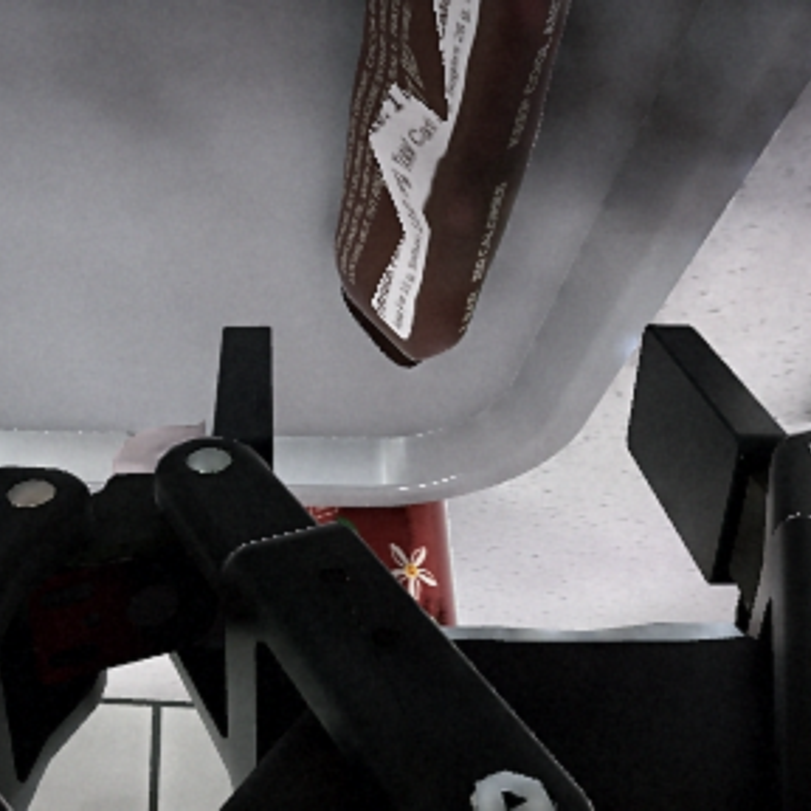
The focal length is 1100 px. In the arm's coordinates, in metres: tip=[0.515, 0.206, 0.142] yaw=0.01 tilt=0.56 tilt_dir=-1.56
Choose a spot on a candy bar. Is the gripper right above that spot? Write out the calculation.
Candy bar: pixel (418, 280)
Where the gripper would land: (419, 108)
Error right in the image ≈ 0.004 m
Error up in the image ≈ -0.041 m
Image right, in the arm's axes = (cos(yaw), sin(yaw)) = (cos(0.01), sin(0.01)) = (1.000, 0.010)
Image up, in the arm's axes = (-sin(yaw), cos(yaw)) = (-0.010, 1.000)
Move = error right × image right + error up × image up = 0.004 × (1.000, 0.010) + (-0.041) × (-0.010, 1.000) = (0.004, -0.041) m
Target = tip + move = (0.515, 0.206) + (0.004, -0.041) = (0.519, 0.165) m
Length of the move = √(0.004² + (-0.041)²) = 0.041 m
Lined up (within 0.02 m)? 0.041 ≥ 0.02, so no
